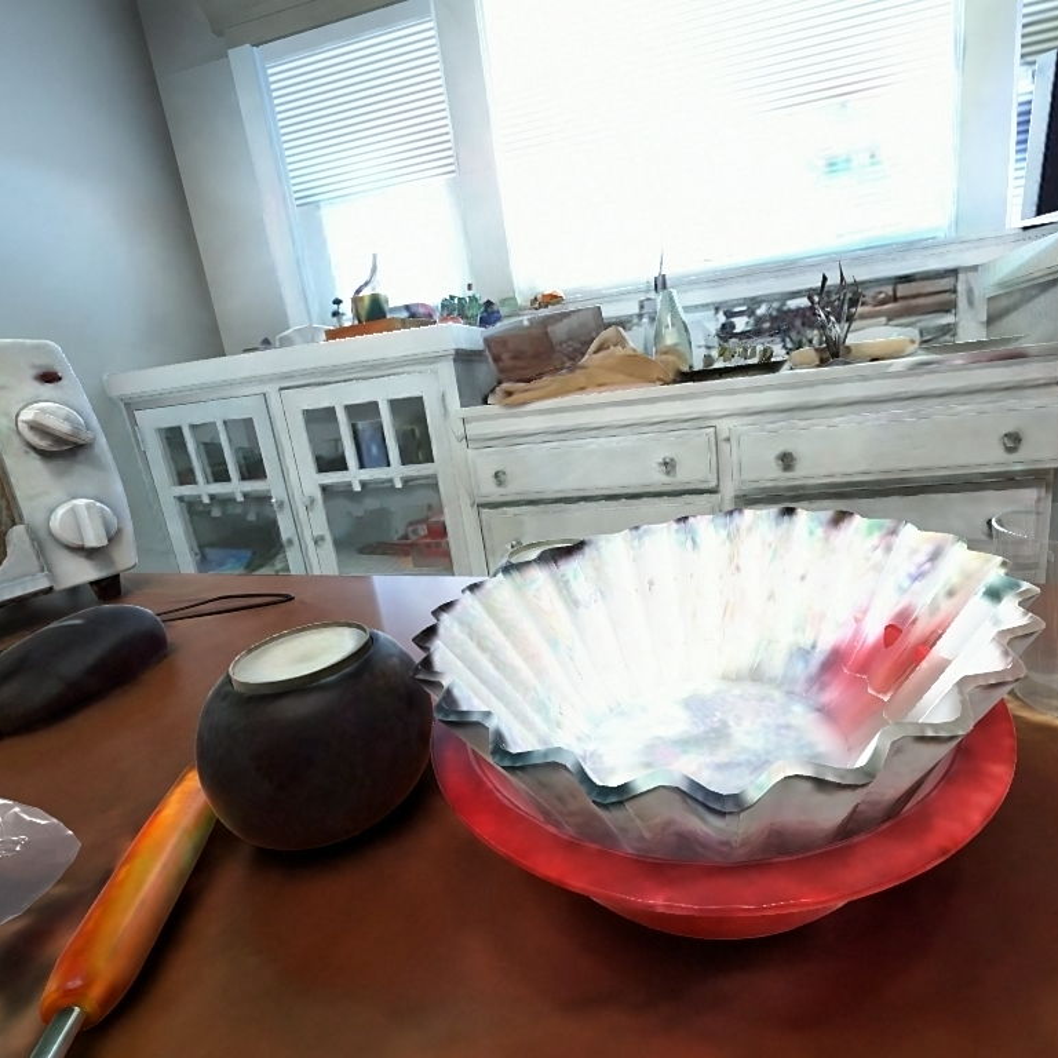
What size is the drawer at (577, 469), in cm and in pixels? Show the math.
Real span ≈ 63.6 cm
Edges: (471, 479), (717, 456)
Span in pixels = √((717 - 471)² + (479 - 456)²) = 247 px
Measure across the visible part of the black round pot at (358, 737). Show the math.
Real span ≈ 4.7 cm
Edges: (299, 687), (345, 838)
Span in pixels = √((345 - 299)² + (838 - 687)²) = 158 px
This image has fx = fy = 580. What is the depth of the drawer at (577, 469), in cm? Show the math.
Depth = focal length × real span / span in pixels = 580 × 63.6 / 247 = 149.3 cm
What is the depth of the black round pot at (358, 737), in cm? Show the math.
Depth = focal length × real span / span in pixels = 580 × 4.7 / 158 = 17.3 cm
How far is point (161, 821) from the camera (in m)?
0.170
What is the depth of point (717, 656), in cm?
21.1
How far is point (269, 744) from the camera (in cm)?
15.6
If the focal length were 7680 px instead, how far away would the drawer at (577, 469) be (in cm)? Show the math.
Depth = focal length × real span / span in pixels = 7680 × 63.6 / 247 = 1977.5 cm
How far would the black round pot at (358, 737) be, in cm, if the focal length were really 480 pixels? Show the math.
Depth = focal length × real span / span in pixels = 480 × 4.7 / 158 = 14.3 cm
